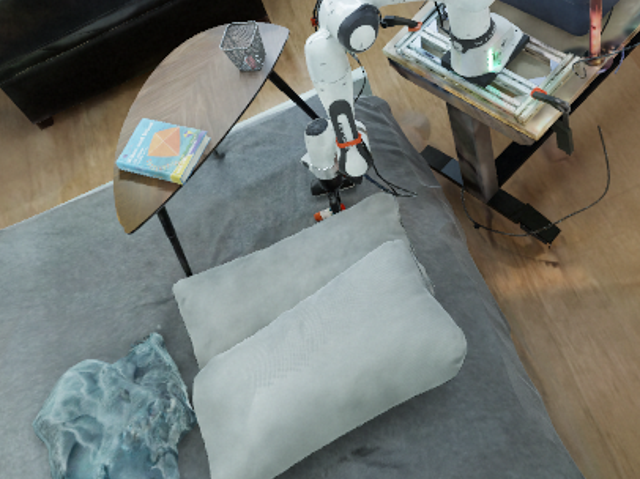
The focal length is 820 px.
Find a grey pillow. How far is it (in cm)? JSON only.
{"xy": [363, 374], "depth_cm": 214.3}
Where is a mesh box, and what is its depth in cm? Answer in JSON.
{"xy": [259, 54], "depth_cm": 233.4}
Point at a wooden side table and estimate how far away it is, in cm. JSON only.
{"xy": [213, 96], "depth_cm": 237.6}
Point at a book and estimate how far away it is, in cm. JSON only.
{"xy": [156, 159], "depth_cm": 229.1}
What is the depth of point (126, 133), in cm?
242.5
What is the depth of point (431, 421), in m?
2.272
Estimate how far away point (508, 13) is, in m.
2.519
